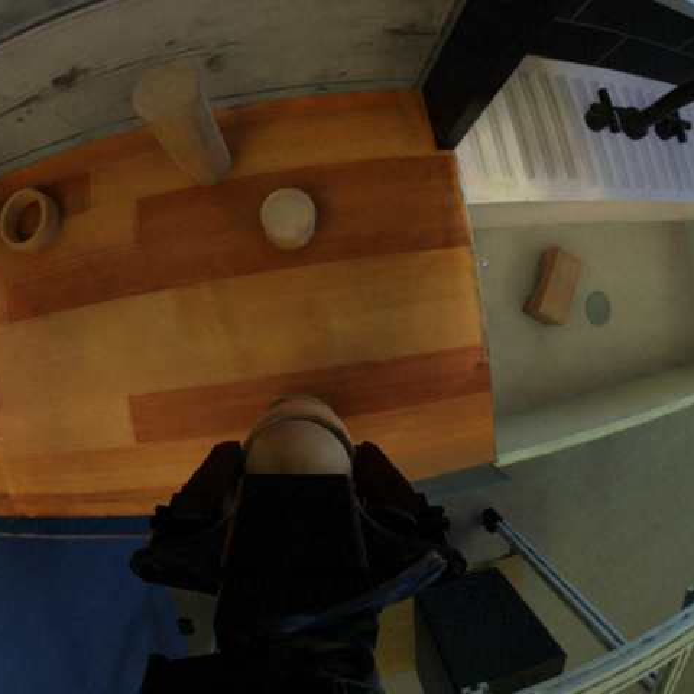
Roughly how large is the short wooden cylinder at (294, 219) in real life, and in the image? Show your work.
Physical size ≈ 2.8 cm
Edge pixels: (260, 219), (314, 219)
Size in pixels = 314 - 260 = 54 px
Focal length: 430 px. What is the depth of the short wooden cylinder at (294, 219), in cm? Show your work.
Depth = focal length × physical size / size in pixels = 430 × 2.8 / 54 = 22.3 cm
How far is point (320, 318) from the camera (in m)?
0.245
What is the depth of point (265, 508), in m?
0.091
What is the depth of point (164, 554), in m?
0.109
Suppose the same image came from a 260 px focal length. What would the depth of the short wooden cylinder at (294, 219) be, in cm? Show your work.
Depth = focal length × physical size / size in pixels = 260 × 2.8 / 54 = 13.5 cm
